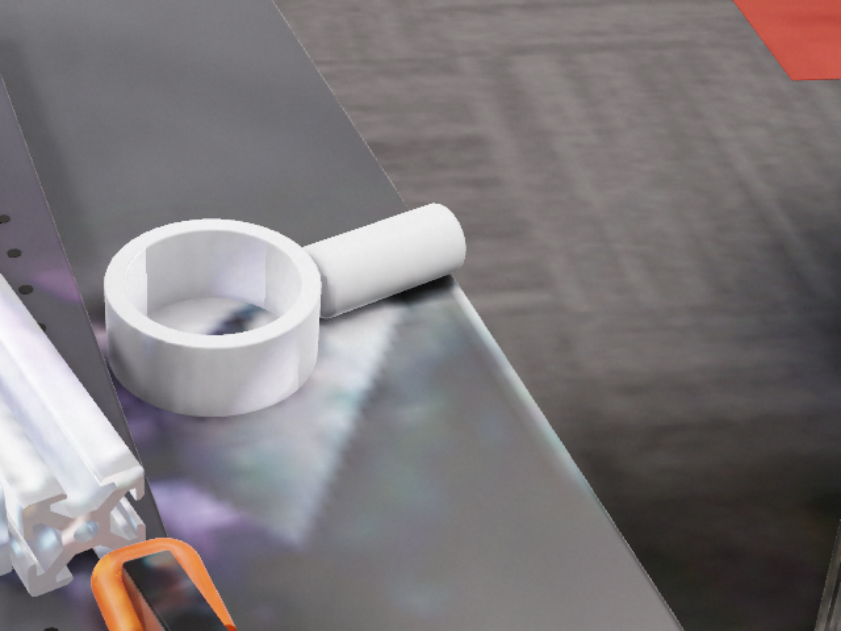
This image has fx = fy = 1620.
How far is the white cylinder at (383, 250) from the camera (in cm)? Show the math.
Physical span ≈ 3.1 cm
Edges: (374, 223), (397, 292)
Span in the image = √((397 − 374)² + (292 − 223)²) = 73 px
Distance from the camera = focal length × physical span / span in the image = 1620 × 3.1 / 73 = 68.8 cm
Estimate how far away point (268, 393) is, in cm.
63.6
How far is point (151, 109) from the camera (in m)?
0.812
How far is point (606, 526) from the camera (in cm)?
60.5
